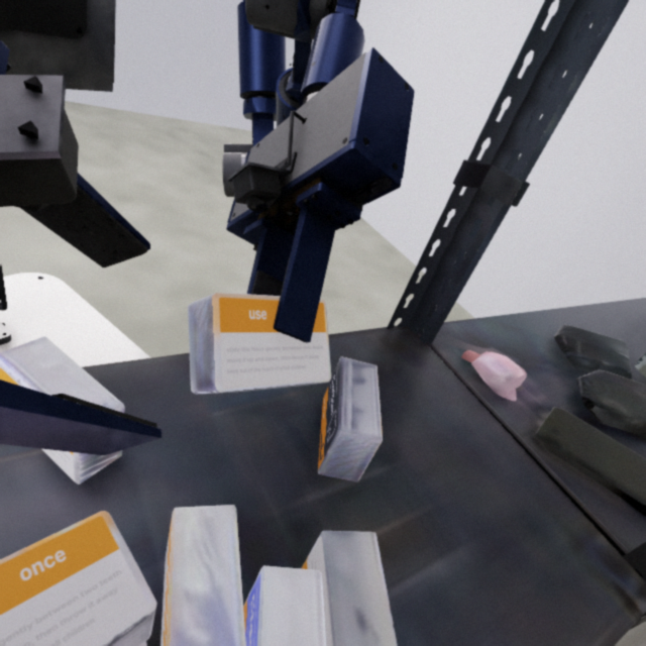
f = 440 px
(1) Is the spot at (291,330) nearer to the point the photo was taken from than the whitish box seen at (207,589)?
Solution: no
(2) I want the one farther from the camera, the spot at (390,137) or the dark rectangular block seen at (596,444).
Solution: For the spot at (390,137) versus the dark rectangular block seen at (596,444), the deeper object is the dark rectangular block seen at (596,444).
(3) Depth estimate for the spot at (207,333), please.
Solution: From the viewpoint of this photo, the spot at (207,333) is 9.8 in away.
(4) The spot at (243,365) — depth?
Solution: In camera coordinates, the spot at (243,365) has a depth of 10.0 in.
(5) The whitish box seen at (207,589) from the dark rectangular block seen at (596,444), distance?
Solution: The distance from the whitish box seen at (207,589) to the dark rectangular block seen at (596,444) is 17.1 in.
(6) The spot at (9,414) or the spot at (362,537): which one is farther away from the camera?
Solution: In terms of distance to the camera, between the spot at (9,414) and the spot at (362,537) the larger belongs to the spot at (362,537).
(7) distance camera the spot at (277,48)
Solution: Measured from the camera, the spot at (277,48) is 23.7 in away.
